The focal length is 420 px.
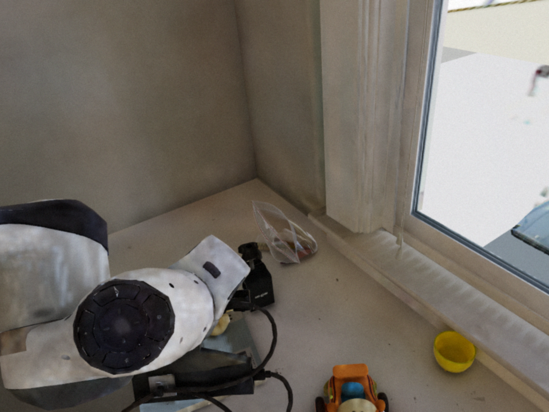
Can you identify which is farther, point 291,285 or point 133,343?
point 291,285

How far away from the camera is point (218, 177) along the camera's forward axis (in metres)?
1.088

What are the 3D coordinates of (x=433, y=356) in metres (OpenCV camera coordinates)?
(0.244, 0.231, 0.634)

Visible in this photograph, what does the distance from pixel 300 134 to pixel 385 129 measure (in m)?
0.244

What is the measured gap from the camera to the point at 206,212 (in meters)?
1.026

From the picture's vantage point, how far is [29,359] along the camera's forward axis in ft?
1.124

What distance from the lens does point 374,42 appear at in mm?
593

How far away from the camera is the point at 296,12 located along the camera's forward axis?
75.3 cm

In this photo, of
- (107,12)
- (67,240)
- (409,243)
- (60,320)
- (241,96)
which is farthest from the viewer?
(241,96)

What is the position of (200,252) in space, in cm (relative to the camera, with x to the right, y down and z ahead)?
(-8.2, 5.1, 47.2)

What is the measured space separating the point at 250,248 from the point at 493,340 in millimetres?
383

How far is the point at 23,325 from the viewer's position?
1.146 ft

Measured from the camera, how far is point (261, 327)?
71.5 centimetres

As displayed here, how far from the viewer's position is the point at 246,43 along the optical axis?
944 millimetres

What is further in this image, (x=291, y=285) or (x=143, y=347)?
(x=291, y=285)

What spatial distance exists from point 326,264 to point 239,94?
472 millimetres

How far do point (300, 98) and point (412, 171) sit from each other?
0.285 meters
